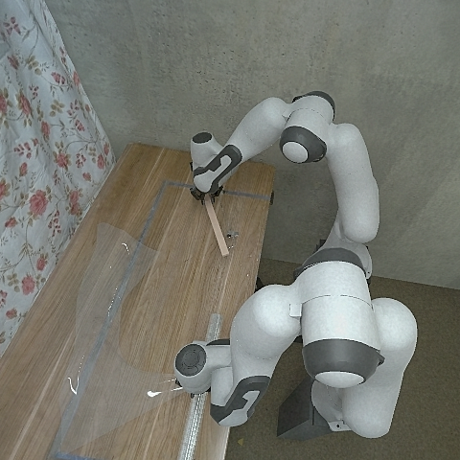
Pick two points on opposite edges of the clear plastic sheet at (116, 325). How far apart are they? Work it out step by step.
Physical size ~ 73.4 cm
Edges: (115, 203), (118, 429)
Apparent size = sqrt((118 - 115)**2 + (429 - 203)**2) = 226 px
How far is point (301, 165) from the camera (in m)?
1.60
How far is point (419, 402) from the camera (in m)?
1.85
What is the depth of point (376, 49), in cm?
113.9
